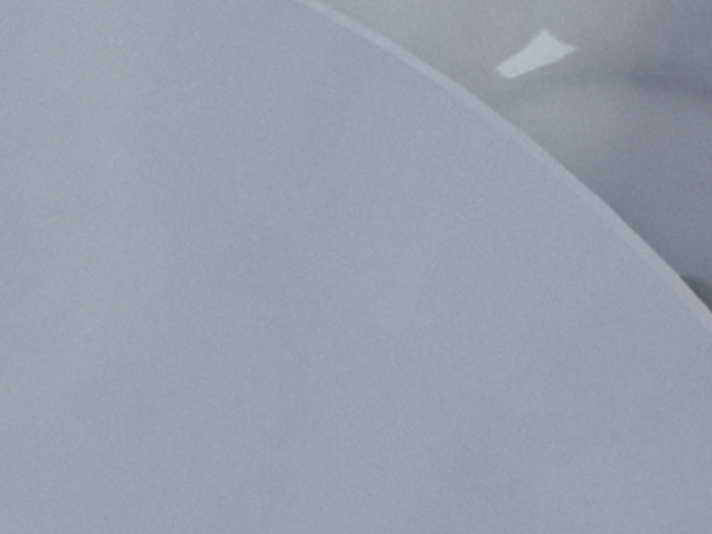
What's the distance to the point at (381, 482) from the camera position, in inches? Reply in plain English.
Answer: It's about 4.3 in away.
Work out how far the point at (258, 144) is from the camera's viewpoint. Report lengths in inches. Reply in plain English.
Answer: It's about 4.7 in away.
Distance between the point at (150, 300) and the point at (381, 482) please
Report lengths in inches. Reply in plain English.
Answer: Just about 0.8 in.
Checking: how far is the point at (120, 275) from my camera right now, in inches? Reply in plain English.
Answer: Depth: 4.7 in.
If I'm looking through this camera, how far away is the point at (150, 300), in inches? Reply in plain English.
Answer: Roughly 4.7 in from the viewpoint.
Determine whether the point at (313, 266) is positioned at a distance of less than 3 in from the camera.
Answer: No
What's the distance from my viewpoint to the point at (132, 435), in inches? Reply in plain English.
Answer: It's about 4.6 in away.
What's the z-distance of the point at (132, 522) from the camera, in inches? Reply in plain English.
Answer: Its depth is about 4.5 in.
